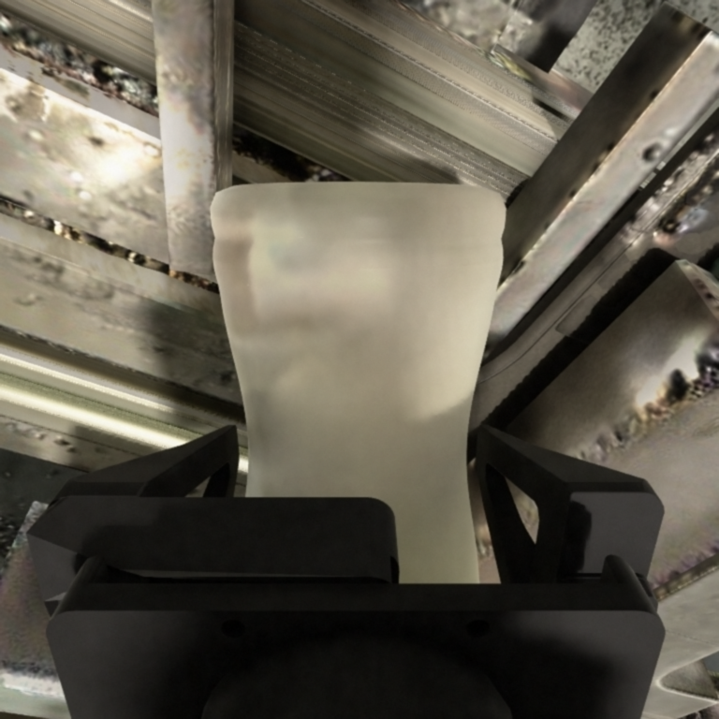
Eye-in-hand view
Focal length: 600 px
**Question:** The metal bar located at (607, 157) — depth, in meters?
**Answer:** 0.164 m

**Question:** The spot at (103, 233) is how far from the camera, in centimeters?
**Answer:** 21.6 cm

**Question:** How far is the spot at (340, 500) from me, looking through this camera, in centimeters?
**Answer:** 12.0 cm

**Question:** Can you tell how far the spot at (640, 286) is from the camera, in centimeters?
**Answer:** 21.2 cm

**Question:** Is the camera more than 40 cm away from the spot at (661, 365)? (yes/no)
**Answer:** No

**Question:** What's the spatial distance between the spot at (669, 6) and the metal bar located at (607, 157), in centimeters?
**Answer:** 4.3 cm

